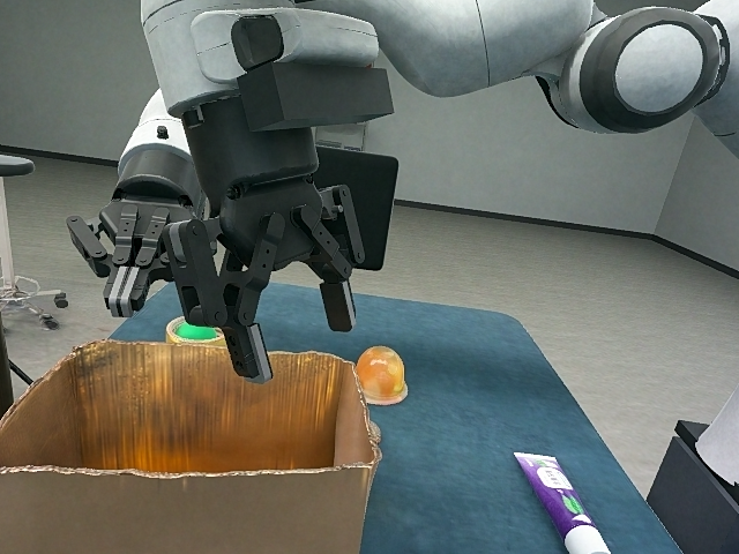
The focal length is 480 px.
The spot at [540, 52]: more than 10 inches from the lens or not? Reply YES or NO.
Answer: YES
The toothpaste tube at [552, 481] — depth?
Answer: Close to 20.4 inches.
i need the depth for the spot at [624, 84]
Answer: That's 15.8 inches.
Give me the depth of the spot at [177, 461].
Answer: It's about 17.2 inches away.
Is the spot at [295, 417] or is the spot at [34, 492] the farther one from the camera?
Answer: Probably the spot at [295, 417].
Camera-to-spot at [283, 92] range?
Answer: Looks like 8.5 inches.
Find the distance between the spot at [338, 436] and the camera.
Answer: That's 17.6 inches.
